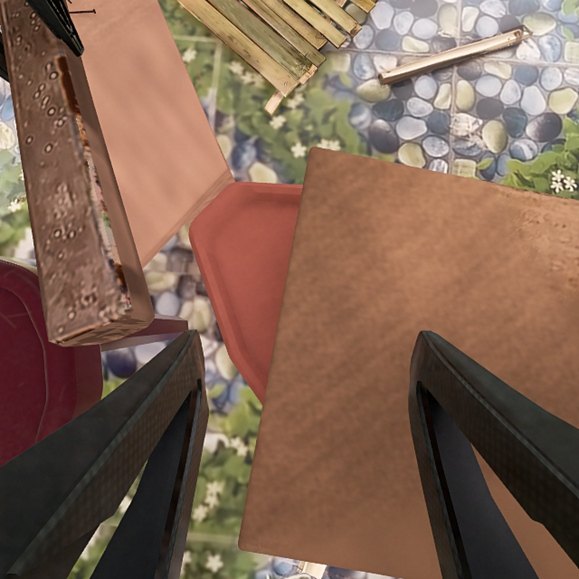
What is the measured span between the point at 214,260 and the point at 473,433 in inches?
11.20

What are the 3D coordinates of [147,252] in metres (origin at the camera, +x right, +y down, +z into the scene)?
(-0.143, -0.037, 0.366)

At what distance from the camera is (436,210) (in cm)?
21.5

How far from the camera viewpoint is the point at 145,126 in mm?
376

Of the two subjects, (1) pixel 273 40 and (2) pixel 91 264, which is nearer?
(2) pixel 91 264

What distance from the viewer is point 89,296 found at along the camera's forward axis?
0.153 metres

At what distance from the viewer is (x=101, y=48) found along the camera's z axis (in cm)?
38.4

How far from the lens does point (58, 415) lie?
25.1 cm

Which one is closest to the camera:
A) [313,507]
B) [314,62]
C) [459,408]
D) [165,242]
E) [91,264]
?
[459,408]

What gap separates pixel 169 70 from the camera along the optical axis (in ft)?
1.249

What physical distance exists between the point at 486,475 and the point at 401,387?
0.218 feet

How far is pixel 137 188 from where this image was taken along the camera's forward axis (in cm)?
37.1

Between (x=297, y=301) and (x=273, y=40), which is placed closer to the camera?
(x=297, y=301)

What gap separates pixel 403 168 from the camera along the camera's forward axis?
0.713 ft

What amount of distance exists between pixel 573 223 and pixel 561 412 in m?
0.109

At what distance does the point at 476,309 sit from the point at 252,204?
8.10 inches

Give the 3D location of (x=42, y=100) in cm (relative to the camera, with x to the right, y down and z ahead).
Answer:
(-12.6, -9.6, 18.5)
